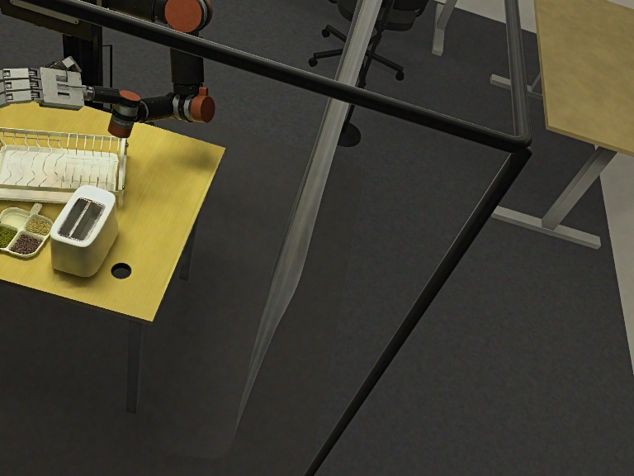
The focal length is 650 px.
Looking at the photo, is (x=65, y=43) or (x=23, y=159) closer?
(x=23, y=159)

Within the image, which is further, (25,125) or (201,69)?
(25,125)

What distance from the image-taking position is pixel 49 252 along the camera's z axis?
197.7 cm

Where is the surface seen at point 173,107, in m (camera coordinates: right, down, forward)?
(-0.473, -0.430, 2.137)

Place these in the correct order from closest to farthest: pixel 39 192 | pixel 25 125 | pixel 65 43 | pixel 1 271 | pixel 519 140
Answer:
pixel 519 140
pixel 1 271
pixel 39 192
pixel 25 125
pixel 65 43

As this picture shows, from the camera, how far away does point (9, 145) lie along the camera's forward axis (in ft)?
7.119

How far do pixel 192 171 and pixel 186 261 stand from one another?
0.599 meters

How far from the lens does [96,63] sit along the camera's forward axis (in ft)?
8.365

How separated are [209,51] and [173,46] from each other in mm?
45

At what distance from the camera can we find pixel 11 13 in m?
2.141

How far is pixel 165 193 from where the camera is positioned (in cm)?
222.9

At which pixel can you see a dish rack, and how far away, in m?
[119,192], 2.084 m

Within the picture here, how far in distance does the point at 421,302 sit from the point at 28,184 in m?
1.530

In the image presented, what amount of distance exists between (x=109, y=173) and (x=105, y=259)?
355mm

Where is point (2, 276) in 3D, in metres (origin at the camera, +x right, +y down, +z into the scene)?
(-0.920, 0.112, 1.889)

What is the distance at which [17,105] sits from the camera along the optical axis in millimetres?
2321

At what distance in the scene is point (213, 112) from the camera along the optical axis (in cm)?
216.4

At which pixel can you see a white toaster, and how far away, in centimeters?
[82,253], 185.0 centimeters

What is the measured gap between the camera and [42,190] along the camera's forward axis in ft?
6.660
